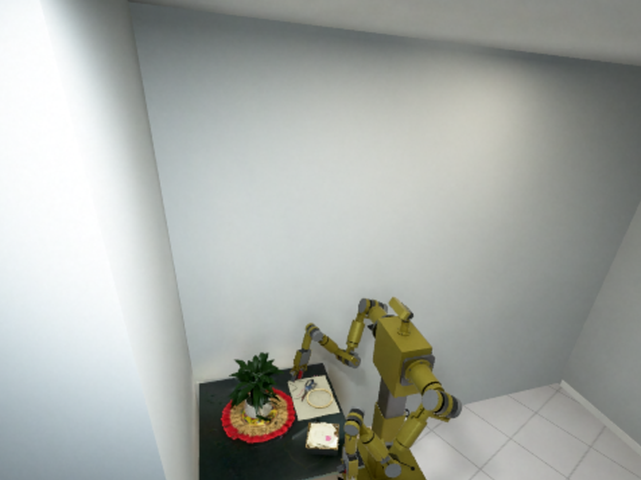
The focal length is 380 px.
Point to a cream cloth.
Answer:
(306, 412)

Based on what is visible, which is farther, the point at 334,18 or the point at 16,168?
the point at 334,18

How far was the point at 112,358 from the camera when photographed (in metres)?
0.909

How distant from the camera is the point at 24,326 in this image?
834mm

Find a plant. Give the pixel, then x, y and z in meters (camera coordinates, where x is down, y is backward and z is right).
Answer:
(261,366), at (0.707, -1.980, -0.300)

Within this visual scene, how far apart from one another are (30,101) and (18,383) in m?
0.616

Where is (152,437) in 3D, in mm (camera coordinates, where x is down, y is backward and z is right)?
(567, -1020, -462)

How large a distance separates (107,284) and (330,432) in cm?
143.5

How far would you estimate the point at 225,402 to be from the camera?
2091mm

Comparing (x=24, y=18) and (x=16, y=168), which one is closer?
(x=24, y=18)

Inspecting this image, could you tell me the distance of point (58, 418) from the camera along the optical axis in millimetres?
928

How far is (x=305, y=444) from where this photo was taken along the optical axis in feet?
5.976

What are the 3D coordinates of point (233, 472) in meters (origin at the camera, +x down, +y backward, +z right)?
(1.121, -1.671, -0.401)

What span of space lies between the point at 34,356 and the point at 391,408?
1.618 m

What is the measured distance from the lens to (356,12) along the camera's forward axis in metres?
1.374

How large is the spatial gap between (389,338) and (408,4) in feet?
4.313

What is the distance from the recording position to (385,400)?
1915mm

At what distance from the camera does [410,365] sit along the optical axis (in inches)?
65.30

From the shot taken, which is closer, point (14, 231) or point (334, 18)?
point (14, 231)
